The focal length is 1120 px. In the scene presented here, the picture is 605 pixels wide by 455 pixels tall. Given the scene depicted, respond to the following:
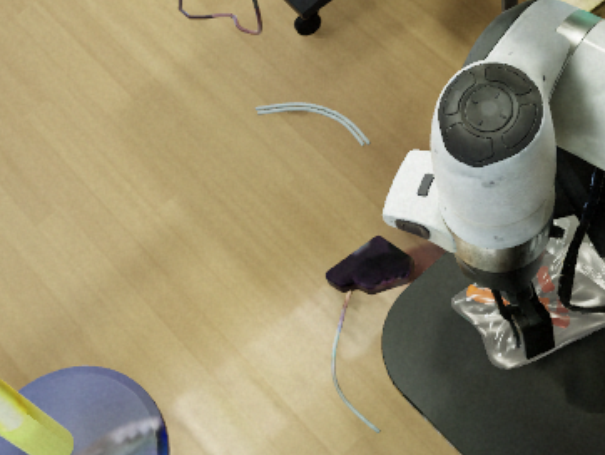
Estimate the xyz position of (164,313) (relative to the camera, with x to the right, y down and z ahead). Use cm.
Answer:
(-23.1, 14.5, 190.3)

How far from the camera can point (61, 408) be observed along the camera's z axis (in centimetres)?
182.0

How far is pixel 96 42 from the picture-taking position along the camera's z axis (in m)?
2.185

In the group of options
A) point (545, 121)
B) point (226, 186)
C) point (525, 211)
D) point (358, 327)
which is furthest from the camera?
point (226, 186)

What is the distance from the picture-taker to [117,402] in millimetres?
1812

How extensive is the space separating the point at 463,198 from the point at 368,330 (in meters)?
1.085

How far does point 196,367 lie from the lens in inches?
72.82

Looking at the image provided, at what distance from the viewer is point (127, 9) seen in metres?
2.209

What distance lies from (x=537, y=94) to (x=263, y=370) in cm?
117.5

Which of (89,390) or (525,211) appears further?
(89,390)

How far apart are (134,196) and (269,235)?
0.266 m

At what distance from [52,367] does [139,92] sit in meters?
0.543

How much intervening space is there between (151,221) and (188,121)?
0.209m

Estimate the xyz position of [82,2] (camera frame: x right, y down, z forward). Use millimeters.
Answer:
(-434, -445, 2236)

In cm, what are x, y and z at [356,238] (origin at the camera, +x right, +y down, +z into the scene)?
(9.3, 1.8, 190.0)

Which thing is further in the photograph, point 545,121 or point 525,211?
point 525,211

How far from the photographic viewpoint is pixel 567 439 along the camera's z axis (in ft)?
3.256

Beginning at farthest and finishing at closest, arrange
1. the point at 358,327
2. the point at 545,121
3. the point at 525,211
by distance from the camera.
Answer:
the point at 358,327
the point at 525,211
the point at 545,121

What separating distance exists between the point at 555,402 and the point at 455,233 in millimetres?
266

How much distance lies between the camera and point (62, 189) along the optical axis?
2.049 meters

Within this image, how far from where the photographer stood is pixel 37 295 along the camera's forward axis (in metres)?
1.962

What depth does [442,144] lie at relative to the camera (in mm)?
731

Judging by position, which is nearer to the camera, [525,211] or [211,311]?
[525,211]
